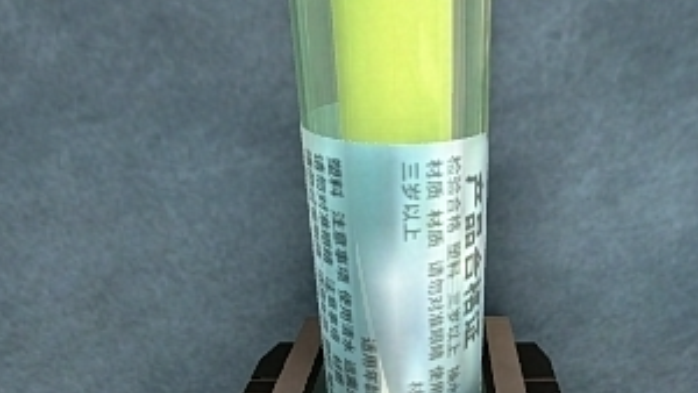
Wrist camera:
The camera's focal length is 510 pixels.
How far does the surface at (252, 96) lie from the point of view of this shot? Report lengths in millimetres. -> 104 mm
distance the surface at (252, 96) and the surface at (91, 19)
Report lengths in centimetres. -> 3.1 cm
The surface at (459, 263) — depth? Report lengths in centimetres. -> 7.5 cm
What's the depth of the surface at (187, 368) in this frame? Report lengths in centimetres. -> 13.1 cm
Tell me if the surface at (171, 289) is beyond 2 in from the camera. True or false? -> true
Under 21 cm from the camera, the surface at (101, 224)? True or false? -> true
